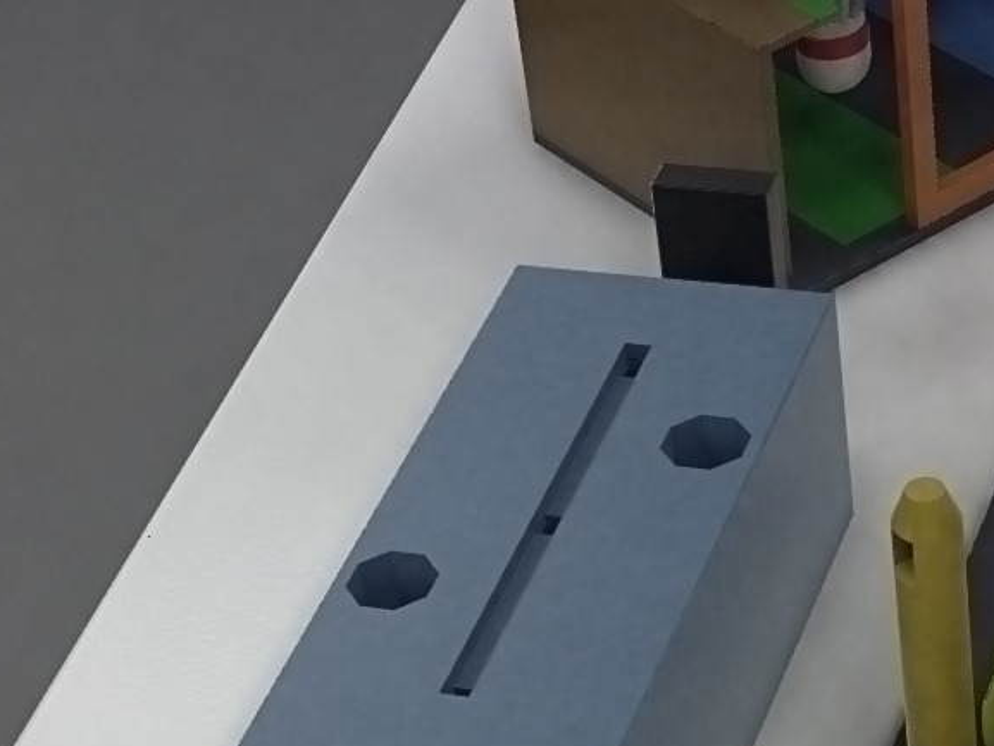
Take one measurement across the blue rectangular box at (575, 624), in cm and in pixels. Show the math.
True size ≈ 14.1 cm
Endpoints: (361, 532), (769, 708)
Apparent size = √((769 − 361)² + (708 − 532)²) = 444 px
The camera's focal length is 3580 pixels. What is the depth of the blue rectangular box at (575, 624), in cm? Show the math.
Distance = focal length × true size / apparent size = 3580 × 14.1 / 444 = 113.7 cm
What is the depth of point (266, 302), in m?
2.755
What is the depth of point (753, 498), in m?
1.074
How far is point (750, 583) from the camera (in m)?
1.082
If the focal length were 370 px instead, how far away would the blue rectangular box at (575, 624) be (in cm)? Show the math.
Distance = focal length × true size / apparent size = 370 × 14.1 / 444 = 11.8 cm
